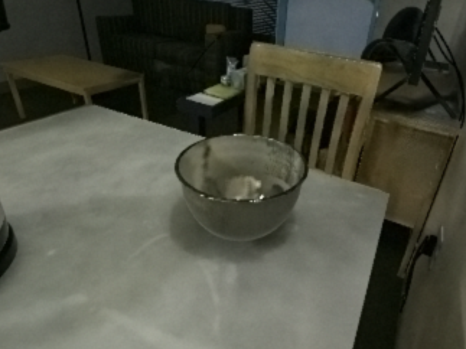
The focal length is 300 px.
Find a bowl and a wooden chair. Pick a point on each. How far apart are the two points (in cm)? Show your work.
Bowl: at (271, 172), depth ~ 47.2 cm
Wooden chair: at (367, 80), depth ~ 86.8 cm
Offset across the image ~ 34.8 cm
Depth offset = 86.8 - 47.2 = 39.6 cm
Total distance = sqrt(offset across the image**2 + depth offset**2) = sqrt(34.8**2 + 39.6**2) = 52.7 cm
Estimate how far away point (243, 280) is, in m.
0.35
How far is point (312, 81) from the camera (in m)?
0.95
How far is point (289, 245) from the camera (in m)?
0.40
